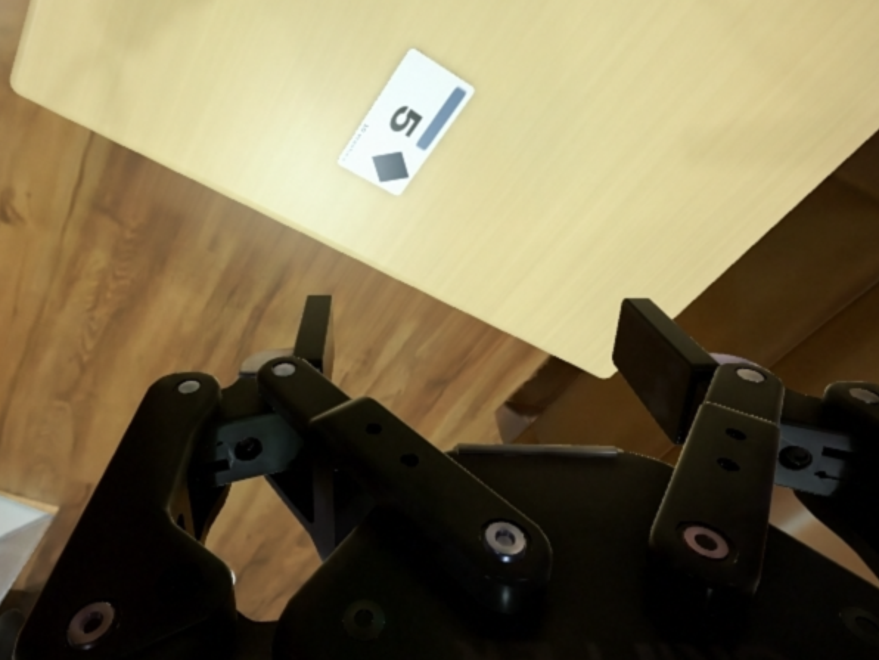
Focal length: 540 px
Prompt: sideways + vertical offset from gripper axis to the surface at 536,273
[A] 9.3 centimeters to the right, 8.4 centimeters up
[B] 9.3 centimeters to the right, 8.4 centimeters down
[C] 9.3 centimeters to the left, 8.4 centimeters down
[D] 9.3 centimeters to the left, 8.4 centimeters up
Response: B

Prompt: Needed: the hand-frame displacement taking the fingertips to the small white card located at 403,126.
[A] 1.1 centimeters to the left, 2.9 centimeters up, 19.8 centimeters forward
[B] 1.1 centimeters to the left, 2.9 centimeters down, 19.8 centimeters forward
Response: A

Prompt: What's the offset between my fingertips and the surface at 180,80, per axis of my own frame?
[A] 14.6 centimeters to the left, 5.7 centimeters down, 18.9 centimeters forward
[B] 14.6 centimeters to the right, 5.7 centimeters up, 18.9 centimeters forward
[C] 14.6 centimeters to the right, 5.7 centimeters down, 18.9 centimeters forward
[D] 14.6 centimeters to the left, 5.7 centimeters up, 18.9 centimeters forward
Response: D

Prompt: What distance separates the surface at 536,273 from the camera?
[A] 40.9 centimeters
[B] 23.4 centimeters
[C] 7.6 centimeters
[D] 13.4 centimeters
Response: A

